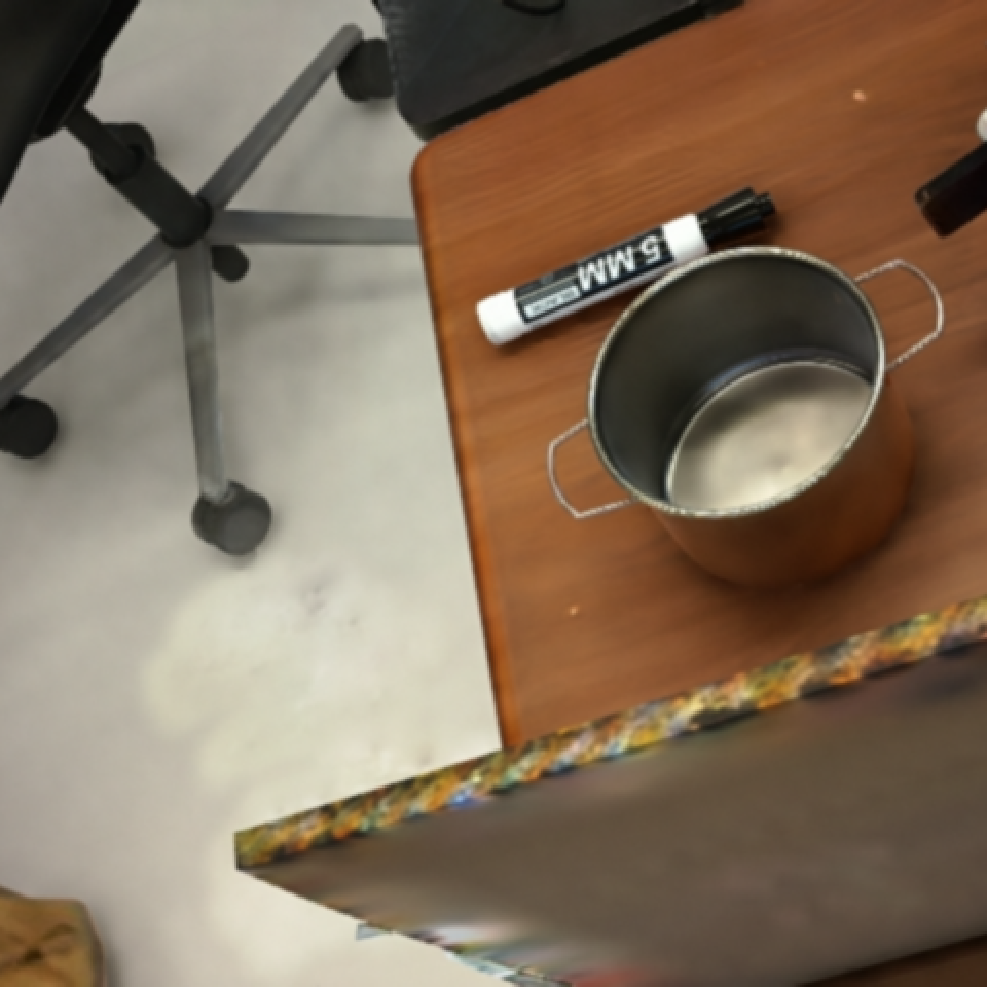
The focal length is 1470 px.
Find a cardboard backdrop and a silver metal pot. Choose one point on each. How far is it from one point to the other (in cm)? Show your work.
Cardboard backdrop: at (963, 753), depth: about 34.4 cm
Silver metal pot: at (770, 492), depth: about 51.0 cm
Difference in the image plane: about 6.7 cm
Depth difference = 51.0 - 34.4 = 16.6 cm
Straight-line distance = sqrt(difference in the image plane^2 + depth difference^2) = sqrt(6.7^2 + 16.6^2) = 17.9 cm
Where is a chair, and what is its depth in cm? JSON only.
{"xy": [60, 52], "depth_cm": 120.2}
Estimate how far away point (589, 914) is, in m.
0.409
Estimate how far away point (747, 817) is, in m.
0.356
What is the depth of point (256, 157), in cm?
170.3
